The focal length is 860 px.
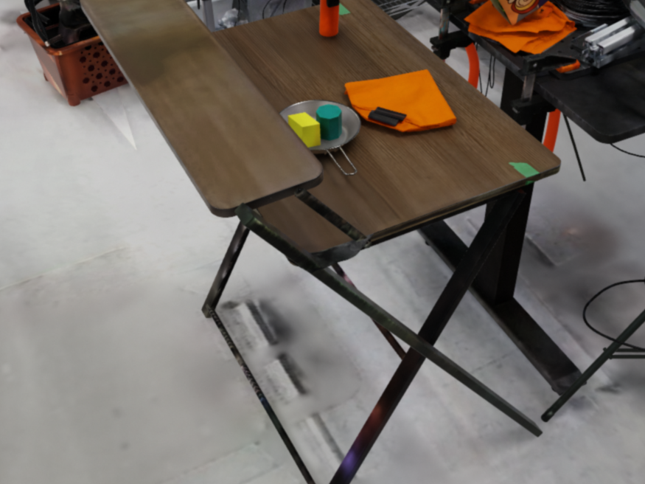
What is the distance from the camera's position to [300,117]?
1305 millimetres

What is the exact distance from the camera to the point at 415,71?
4.844ft

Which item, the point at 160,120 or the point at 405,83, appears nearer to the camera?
the point at 160,120

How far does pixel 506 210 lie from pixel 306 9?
0.62 metres

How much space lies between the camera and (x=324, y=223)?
118.8 cm

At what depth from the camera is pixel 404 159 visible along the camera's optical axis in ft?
4.24

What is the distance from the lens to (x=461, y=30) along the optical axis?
1.55 metres

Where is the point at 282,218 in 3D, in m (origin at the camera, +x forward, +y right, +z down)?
(1.198, -0.056, -0.033)

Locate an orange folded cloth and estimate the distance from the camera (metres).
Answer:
[390,99], 1.375 metres

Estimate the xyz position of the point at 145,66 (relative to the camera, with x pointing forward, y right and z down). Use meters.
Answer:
(1.263, -0.261, -0.259)

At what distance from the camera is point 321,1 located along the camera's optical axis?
1.52 m

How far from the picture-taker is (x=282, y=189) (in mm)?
1043

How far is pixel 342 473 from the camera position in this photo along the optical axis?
1569 millimetres

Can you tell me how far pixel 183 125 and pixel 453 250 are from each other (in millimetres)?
1059

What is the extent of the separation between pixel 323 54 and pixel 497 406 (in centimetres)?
71.6

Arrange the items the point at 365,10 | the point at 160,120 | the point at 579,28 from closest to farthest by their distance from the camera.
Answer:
the point at 160,120, the point at 579,28, the point at 365,10

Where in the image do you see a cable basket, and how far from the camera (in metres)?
[70, 40], 2.622 metres

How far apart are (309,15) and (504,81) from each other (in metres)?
0.39

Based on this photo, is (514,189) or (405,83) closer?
(514,189)
